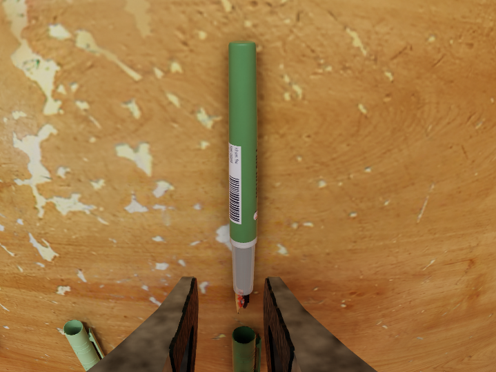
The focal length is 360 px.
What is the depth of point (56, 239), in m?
0.159
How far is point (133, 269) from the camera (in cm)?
16.6
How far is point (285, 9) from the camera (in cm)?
11.6
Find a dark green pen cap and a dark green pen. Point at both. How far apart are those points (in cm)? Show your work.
Dark green pen cap: pixel (245, 362), depth ≈ 17.9 cm
Dark green pen: pixel (247, 211), depth ≈ 13.6 cm
Difference in the image plane ≈ 9.6 cm
Depth difference = 17.9 − 13.6 = 4.3 cm
Distance = √(difference in the image plane² + depth difference²) = √(9.6² + 4.3²) = 10.5 cm
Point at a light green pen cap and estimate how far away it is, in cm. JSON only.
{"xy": [84, 344], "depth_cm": 18.1}
